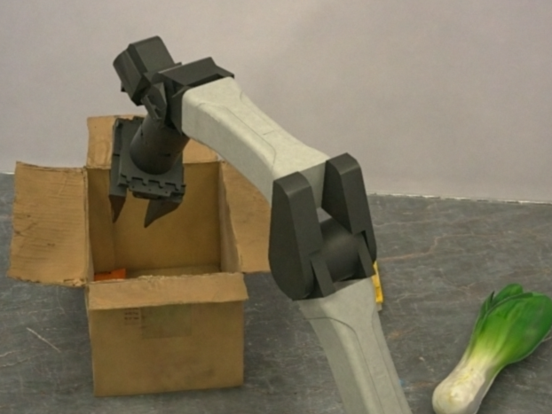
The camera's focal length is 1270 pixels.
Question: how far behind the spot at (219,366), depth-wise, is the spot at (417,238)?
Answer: Approximately 0.30 m

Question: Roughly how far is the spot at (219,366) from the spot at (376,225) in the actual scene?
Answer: Approximately 0.43 m

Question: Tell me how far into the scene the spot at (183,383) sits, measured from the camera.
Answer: Approximately 1.57 m

